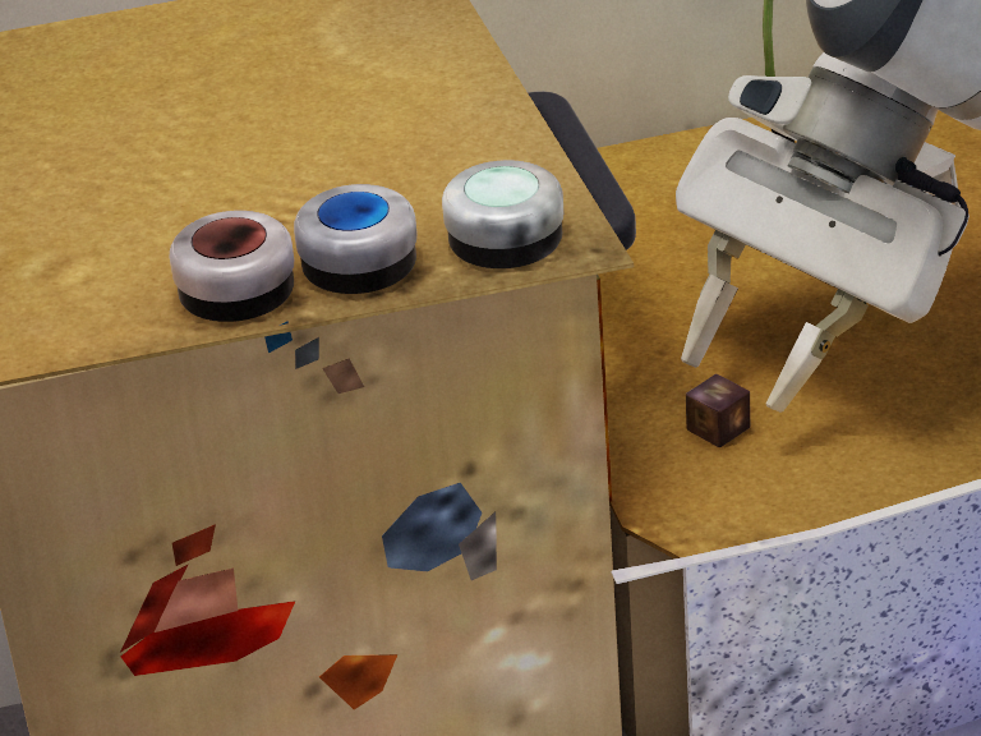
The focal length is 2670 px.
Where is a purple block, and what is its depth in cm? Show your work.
Pixel: (721, 405)
Edge pixels: (718, 374), (718, 446)
Apparent span = 446 - 374 = 72 px
True span ≈ 5.0 cm
Depth = focal length × true span / apparent span = 2670 × 5.0 / 72 = 185.4 cm
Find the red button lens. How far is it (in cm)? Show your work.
Pixel: (216, 238)
Edge pixels: (193, 238), (265, 238)
Apparent span = 265 - 193 = 72 px
True span ≈ 4.3 cm
Depth = focal length × true span / apparent span = 2670 × 4.3 / 72 = 159.5 cm
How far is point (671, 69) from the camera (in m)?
2.080
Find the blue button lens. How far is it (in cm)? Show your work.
Pixel: (357, 211)
Edge pixels: (319, 217), (386, 205)
Apparent span = √((386 - 319)² + (217 - 205)²) = 68 px
True span ≈ 4.1 cm
Depth = focal length × true span / apparent span = 2670 × 4.1 / 68 = 161.0 cm
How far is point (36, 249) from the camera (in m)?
1.647
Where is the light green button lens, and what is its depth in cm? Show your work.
Pixel: (483, 191)
Edge pixels: (464, 186), (537, 186)
Apparent span = 537 - 464 = 73 px
True span ≈ 4.4 cm
Depth = focal length × true span / apparent span = 2670 × 4.4 / 73 = 160.9 cm
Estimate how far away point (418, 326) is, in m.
1.589
